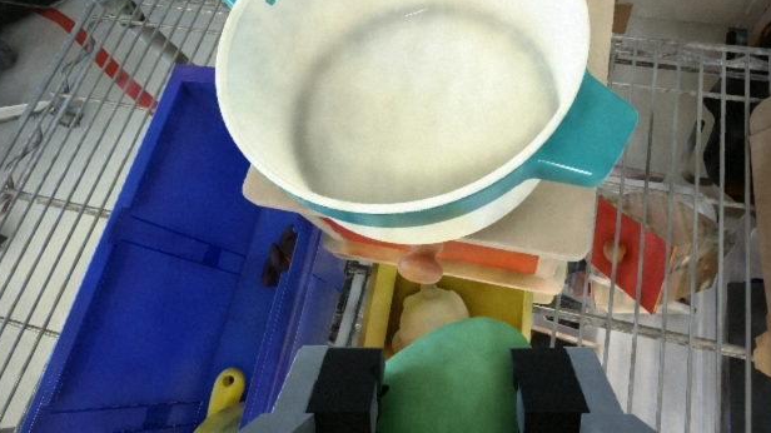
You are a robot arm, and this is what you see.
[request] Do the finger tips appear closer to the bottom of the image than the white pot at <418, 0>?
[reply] Yes.
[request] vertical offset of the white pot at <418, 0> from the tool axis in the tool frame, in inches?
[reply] 2.8 inches up.
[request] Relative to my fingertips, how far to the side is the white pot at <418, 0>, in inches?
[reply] 0.5 inches to the left.
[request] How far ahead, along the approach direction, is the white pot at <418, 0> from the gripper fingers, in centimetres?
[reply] 16.8 centimetres.
